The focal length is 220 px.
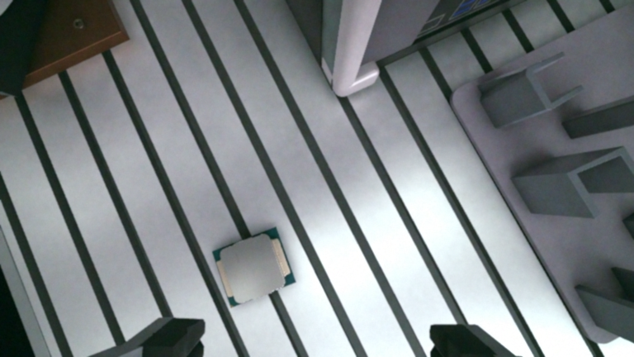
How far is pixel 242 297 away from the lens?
0.540ft

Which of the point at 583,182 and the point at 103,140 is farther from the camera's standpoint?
the point at 103,140

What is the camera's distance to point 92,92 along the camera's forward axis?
0.603 ft

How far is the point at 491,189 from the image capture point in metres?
0.18

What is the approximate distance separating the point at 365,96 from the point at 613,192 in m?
0.18

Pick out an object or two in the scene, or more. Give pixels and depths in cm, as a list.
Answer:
- cpu [265, 259]: 16.7 cm

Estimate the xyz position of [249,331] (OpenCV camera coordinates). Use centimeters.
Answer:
(-5.2, 11.8, 16.9)

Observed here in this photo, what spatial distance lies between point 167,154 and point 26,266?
14.0 cm

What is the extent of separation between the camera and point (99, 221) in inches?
6.91

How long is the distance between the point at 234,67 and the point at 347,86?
99mm

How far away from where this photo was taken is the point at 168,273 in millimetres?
172

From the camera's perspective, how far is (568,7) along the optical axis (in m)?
0.19

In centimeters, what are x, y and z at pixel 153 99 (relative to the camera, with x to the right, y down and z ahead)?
(-13.6, -6.6, 18.3)

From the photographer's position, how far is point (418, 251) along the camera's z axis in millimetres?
173

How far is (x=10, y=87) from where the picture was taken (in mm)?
166

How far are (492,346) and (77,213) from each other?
0.881 feet
